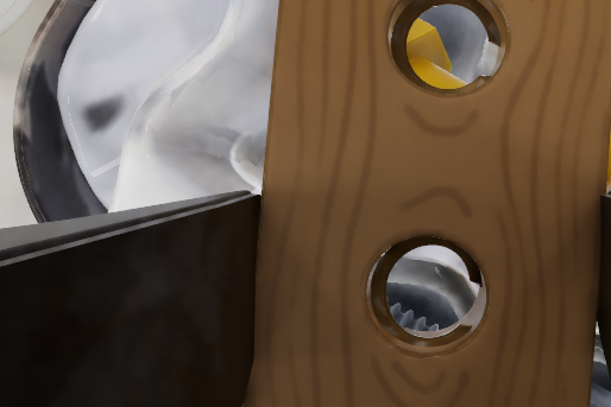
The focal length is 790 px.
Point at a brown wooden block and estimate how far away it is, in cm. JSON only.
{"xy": [367, 191], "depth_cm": 9.2}
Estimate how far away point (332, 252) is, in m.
0.092
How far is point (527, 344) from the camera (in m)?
0.093
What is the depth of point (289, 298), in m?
0.092
